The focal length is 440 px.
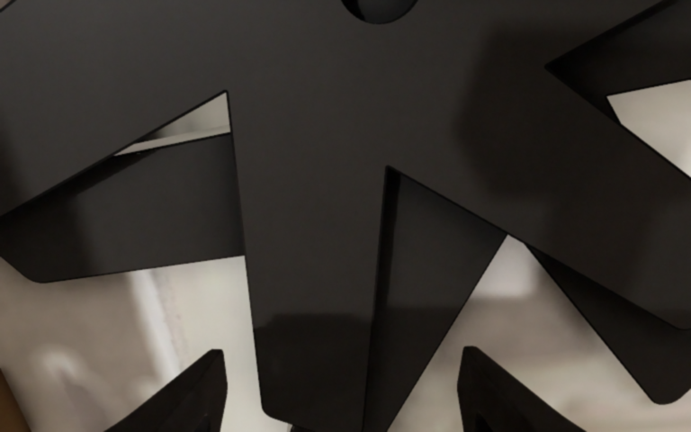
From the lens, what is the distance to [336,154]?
0.095 metres

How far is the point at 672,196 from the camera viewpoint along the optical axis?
100 mm

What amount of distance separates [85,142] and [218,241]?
0.038m

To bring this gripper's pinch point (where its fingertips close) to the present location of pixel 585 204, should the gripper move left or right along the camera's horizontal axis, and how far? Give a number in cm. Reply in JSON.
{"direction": "right", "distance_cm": 5.5}

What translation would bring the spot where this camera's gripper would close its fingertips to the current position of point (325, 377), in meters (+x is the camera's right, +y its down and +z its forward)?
(-0.005, 0.007, 0.014)

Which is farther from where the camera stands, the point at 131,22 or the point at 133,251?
the point at 133,251

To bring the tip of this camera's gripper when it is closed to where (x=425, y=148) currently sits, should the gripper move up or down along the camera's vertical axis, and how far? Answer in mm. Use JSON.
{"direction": "up", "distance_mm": 52}

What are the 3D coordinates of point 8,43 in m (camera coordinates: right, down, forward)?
(-0.065, -0.033, 0.086)

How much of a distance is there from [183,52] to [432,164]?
5.5 centimetres

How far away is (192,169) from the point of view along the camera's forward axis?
4.22 inches

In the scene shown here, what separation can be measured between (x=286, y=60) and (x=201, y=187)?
0.132ft

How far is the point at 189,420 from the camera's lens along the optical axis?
0.085 meters

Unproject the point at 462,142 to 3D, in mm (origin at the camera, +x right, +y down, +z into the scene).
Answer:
(25, -16, 94)

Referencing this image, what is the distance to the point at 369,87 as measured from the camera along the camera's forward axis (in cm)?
8.9

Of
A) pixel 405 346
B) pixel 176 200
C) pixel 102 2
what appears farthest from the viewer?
pixel 405 346

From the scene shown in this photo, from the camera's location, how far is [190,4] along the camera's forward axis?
0.272 feet

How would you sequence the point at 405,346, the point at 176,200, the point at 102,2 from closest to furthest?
the point at 102,2 < the point at 176,200 < the point at 405,346

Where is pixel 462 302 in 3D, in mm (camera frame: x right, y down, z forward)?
(33, 24, 124)

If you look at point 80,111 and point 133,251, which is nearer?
point 80,111

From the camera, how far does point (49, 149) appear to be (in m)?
0.095

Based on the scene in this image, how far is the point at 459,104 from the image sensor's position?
0.091 meters

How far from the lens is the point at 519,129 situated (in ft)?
0.306

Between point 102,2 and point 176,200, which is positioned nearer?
point 102,2

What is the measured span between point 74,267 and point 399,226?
0.088 meters

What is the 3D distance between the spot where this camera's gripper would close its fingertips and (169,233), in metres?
0.056

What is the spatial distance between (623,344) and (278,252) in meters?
0.106

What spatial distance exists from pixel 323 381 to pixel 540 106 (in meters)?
0.089
